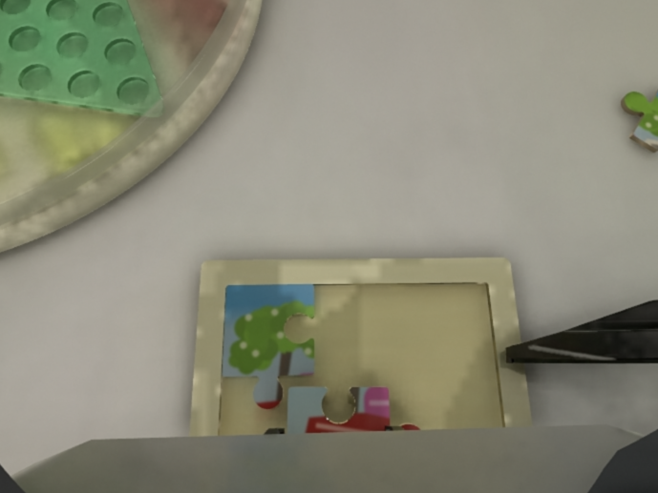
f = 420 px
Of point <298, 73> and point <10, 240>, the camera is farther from point <298, 73>.
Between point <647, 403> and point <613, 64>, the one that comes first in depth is point <647, 403>.
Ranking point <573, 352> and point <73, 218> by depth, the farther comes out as point <73, 218>.
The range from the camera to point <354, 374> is 13.9cm.
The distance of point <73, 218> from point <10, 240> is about 2.0cm.
